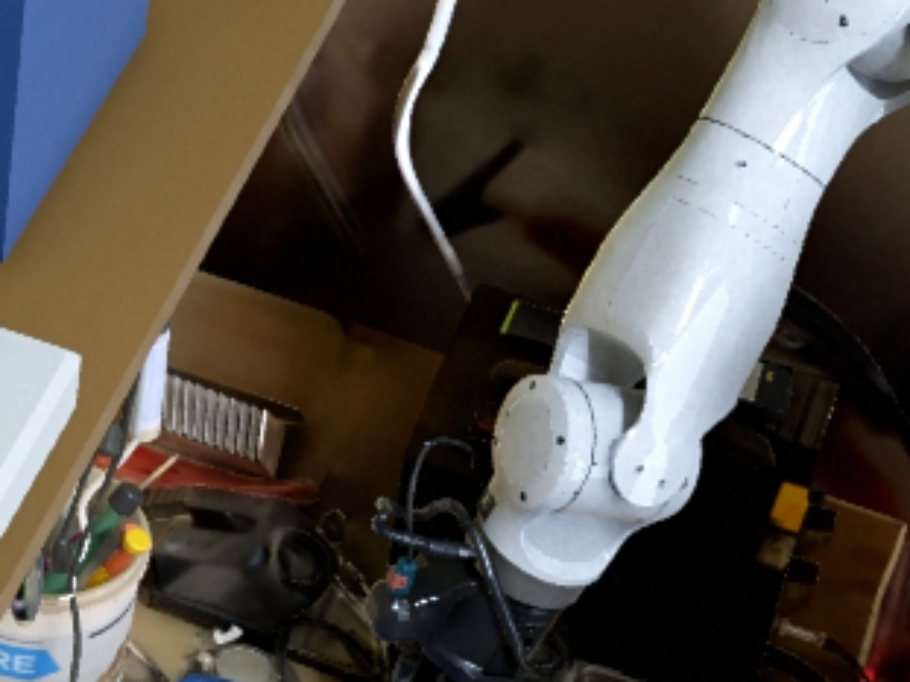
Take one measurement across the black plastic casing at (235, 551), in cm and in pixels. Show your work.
True size ~ 8.2 cm
Opposite edges: (212, 614), (256, 495)
Size in the image = sqrt((256 - 212)**2 + (614 - 495)**2) = 127 px
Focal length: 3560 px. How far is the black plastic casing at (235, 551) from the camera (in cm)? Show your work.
Depth = focal length * true size / size in the image = 3560 * 8.2 / 127 = 229.9 cm
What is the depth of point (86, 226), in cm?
156.9
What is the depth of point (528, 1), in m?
2.528
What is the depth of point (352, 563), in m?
2.352
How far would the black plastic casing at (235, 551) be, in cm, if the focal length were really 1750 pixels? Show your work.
Depth = focal length * true size / size in the image = 1750 * 8.2 / 127 = 113.0 cm
